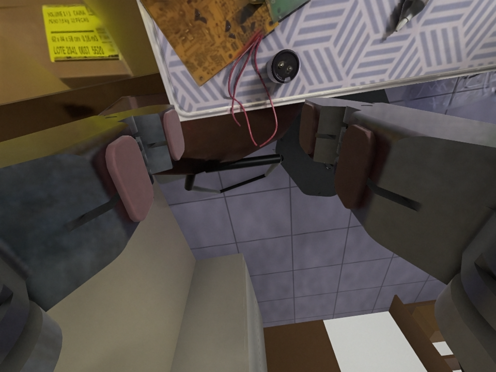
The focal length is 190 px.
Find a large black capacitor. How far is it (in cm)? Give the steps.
Location: (287, 65)
Edges: (268, 77), (298, 57)
Apparent size = √((298 − 268)² + (77 − 57)²) = 36 px
Actual size ≈ 4.4 cm
Depth = focal length × actual size / apparent size = 190 × 4.4 / 36 = 23.2 cm
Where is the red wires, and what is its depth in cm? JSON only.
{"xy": [228, 89], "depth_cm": 24.9}
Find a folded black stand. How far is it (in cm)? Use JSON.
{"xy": [274, 159], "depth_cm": 57.5}
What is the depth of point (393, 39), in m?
0.240
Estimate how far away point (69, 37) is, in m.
0.305
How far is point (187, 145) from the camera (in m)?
0.463
